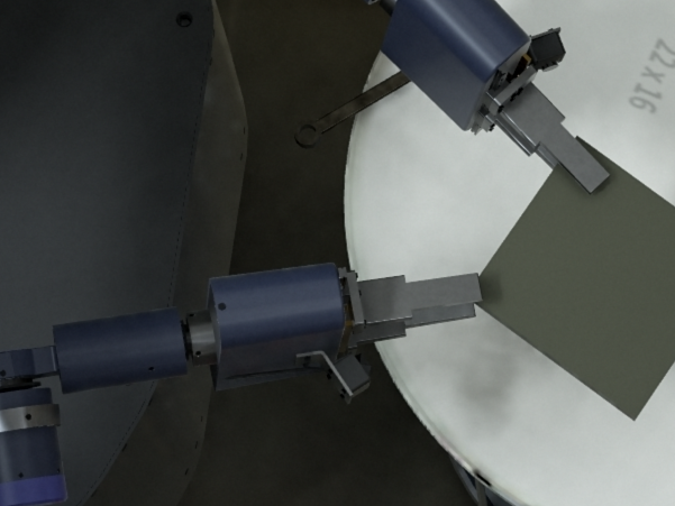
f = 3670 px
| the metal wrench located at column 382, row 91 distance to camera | 2.67 meters |
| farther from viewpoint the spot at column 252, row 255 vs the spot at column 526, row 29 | the spot at column 252, row 255 |
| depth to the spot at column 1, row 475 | 2.40 meters |
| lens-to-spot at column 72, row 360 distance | 2.42 meters |
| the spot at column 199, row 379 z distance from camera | 2.90 meters |
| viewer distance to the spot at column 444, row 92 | 2.52 meters |
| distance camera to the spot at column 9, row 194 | 2.74 meters |
